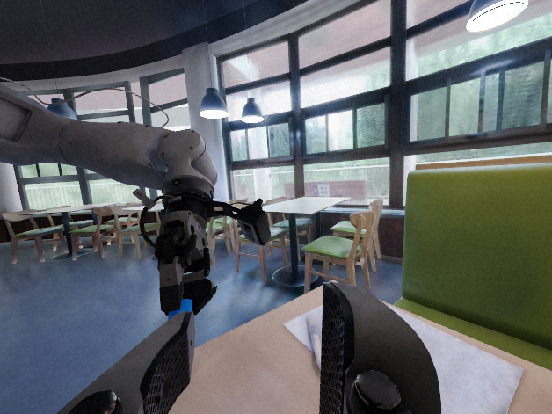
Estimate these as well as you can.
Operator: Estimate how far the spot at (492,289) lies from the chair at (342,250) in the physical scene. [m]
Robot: 0.973 meters.
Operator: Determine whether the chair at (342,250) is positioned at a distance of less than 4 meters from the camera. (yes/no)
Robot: Yes.
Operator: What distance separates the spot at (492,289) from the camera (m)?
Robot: 0.743 meters.
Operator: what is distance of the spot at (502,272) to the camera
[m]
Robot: 0.722 meters.
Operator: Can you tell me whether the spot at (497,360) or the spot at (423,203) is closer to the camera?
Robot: The spot at (497,360).
